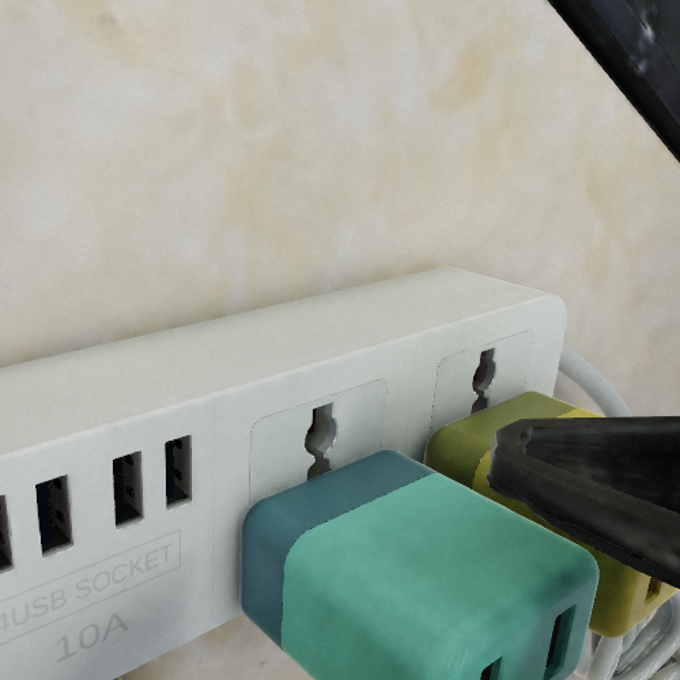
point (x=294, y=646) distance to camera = 12.4 centimetres.
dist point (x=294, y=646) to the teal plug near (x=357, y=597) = 2.1 centimetres.
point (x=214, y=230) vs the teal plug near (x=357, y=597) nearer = The teal plug near (x=357, y=597).
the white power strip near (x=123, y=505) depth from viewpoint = 11.4 centimetres.
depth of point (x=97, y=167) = 12.5 centimetres.
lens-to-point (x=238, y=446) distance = 12.6 centimetres.
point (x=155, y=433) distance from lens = 11.2 centimetres.
